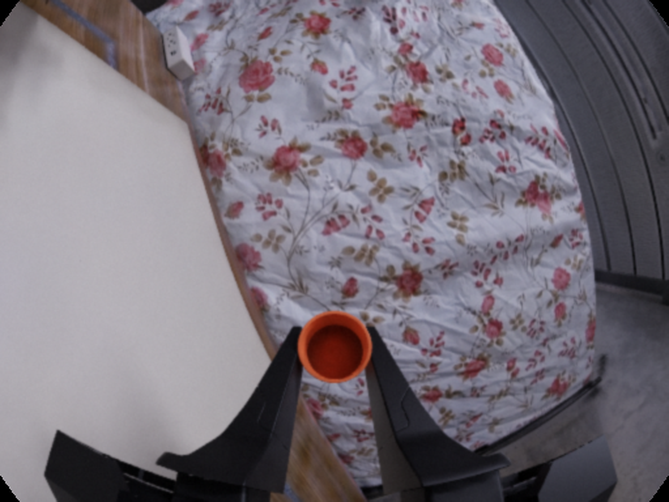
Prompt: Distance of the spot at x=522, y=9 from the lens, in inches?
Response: About 31.8 in.

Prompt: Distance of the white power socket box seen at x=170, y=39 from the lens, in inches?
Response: About 17.5 in.

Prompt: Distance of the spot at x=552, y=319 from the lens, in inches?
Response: About 21.8 in.

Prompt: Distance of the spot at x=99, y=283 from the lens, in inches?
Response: About 7.1 in.

